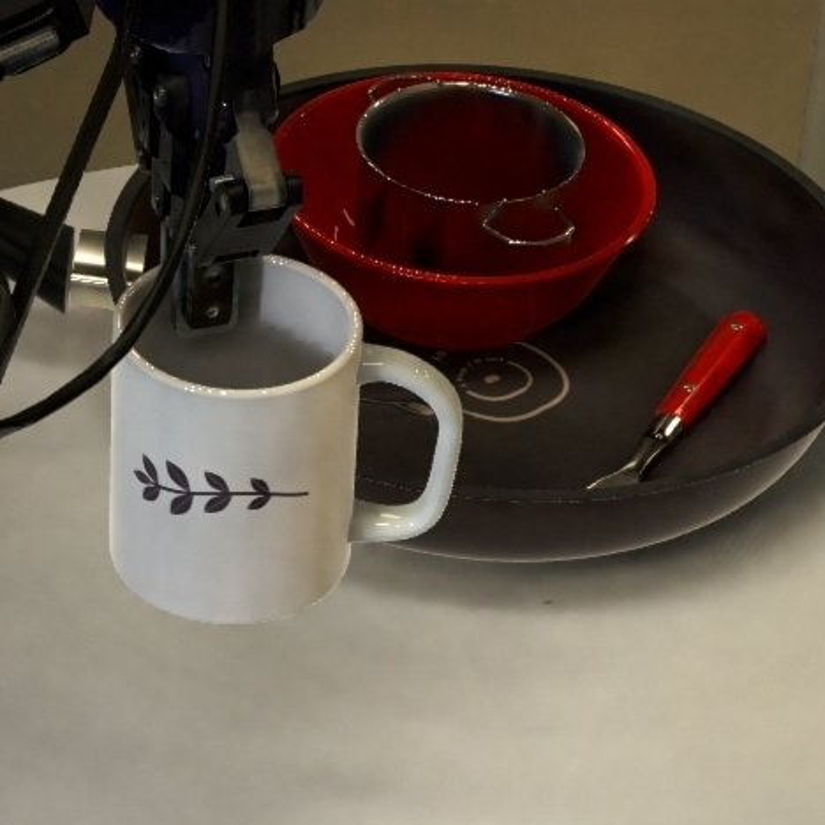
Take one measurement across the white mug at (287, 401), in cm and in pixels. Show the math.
True size ≈ 11.9 cm
Opposite edges: (284, 616), (289, 259)
Size in the image = √((289 - 284)² + (616 - 259)²) = 357 px
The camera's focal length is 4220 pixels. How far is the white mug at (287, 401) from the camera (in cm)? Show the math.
Depth = focal length · true size / size in the image = 4220 · 11.9 / 357 = 140.7 cm
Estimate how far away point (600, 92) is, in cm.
180.7
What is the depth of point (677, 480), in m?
1.580
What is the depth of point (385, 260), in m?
1.724
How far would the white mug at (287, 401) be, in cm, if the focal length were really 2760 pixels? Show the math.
Depth = focal length · true size / size in the image = 2760 · 11.9 / 357 = 92.0 cm
